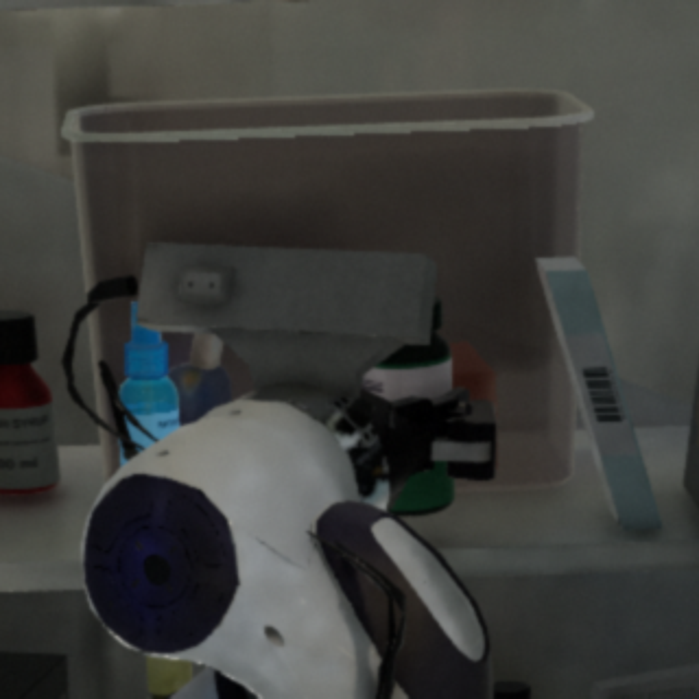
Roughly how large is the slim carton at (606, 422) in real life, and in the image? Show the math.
Real span ≈ 14.4 cm
Edges: (558, 257), (638, 528)
Span in pixels = √((638 - 558)² + (528 - 257)²) = 283 px
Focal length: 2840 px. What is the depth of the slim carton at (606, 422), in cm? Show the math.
Depth = focal length × real span / span in pixels = 2840 × 14.4 / 283 = 144.5 cm
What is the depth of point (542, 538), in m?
1.443
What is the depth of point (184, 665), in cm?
154.8
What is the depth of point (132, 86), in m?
1.661
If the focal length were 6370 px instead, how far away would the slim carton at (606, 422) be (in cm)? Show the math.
Depth = focal length × real span / span in pixels = 6370 × 14.4 / 283 = 324.1 cm
